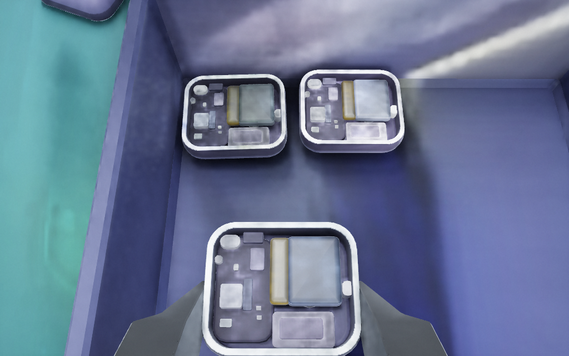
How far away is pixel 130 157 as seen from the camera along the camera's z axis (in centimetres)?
15.9

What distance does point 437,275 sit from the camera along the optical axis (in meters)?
0.19

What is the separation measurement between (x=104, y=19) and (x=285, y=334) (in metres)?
0.19

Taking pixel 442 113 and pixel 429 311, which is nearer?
pixel 429 311

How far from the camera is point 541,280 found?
0.19m

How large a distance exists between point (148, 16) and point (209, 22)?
2.5cm

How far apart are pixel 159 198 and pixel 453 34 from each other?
13.9cm

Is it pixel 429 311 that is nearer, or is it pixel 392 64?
pixel 429 311

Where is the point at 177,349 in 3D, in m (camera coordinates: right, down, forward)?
(-0.022, 0.036, 0.099)

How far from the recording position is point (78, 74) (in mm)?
232

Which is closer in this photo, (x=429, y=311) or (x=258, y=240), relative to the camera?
(x=258, y=240)

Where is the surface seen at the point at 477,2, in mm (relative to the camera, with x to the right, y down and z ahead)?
(75, -68, 184)

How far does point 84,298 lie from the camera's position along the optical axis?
0.13 meters

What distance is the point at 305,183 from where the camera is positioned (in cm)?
20.4

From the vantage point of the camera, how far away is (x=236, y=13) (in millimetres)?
189

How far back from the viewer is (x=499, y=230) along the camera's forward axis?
7.69 inches

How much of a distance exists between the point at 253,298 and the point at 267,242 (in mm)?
17
